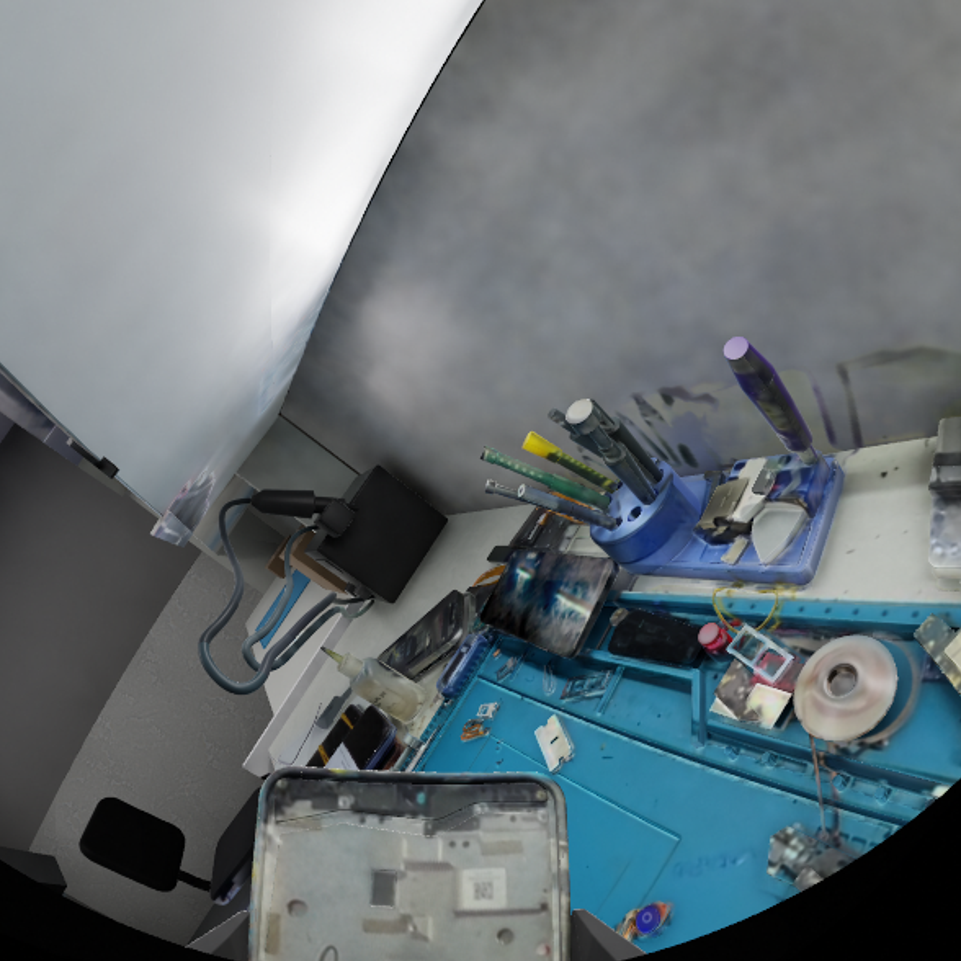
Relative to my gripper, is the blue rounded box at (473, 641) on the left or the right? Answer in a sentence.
The blue rounded box at (473, 641) is positioned to the gripper's right.

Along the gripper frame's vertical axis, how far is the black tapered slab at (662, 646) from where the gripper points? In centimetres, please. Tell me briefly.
Shift 2.0 centimetres up.

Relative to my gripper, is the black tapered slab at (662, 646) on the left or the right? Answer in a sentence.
The black tapered slab at (662, 646) is positioned to the gripper's right.

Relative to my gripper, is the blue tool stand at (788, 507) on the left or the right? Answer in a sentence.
The blue tool stand at (788, 507) is positioned to the gripper's right.

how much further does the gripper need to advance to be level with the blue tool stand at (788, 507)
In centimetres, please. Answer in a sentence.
For the fingertips to be even with the blue tool stand at (788, 507), the arm must advance 15.2 centimetres.

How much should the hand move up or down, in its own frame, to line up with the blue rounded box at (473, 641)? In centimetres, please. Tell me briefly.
The gripper should go 2.3 centimetres down.

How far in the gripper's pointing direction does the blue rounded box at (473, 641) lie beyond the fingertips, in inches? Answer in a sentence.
Along the tool axis, the blue rounded box at (473, 641) sits beyond the tool tip by 14.4 inches.

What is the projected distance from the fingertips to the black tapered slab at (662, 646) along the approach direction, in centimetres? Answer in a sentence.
Along where the gripper points, the separation between its tips and the black tapered slab at (662, 646) is 18.3 centimetres.

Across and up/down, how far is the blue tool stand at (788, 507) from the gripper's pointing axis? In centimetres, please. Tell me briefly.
Go 19.7 centimetres right and 10.1 centimetres up.

